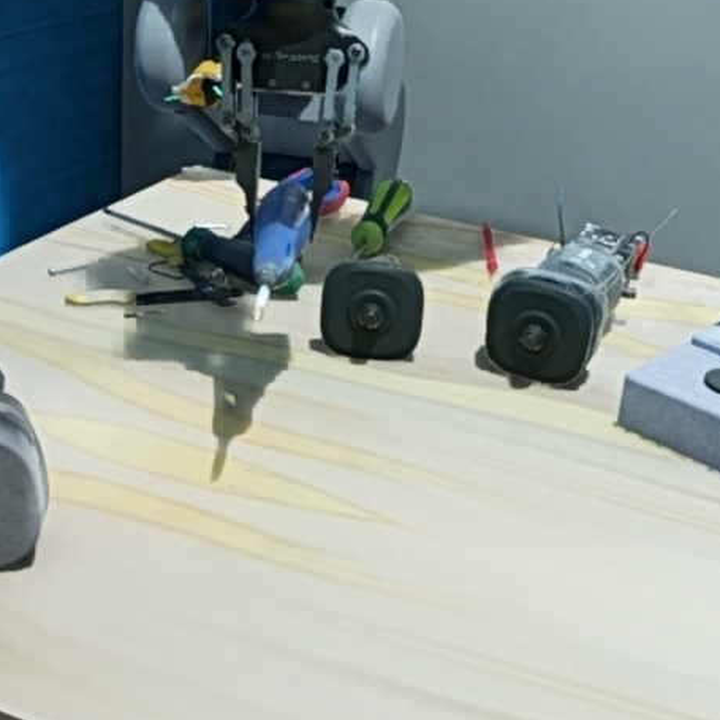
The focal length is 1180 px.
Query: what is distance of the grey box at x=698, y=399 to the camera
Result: about 0.712 m
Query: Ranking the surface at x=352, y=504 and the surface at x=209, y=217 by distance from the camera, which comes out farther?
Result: the surface at x=209, y=217
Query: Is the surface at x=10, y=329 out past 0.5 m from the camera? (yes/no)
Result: yes
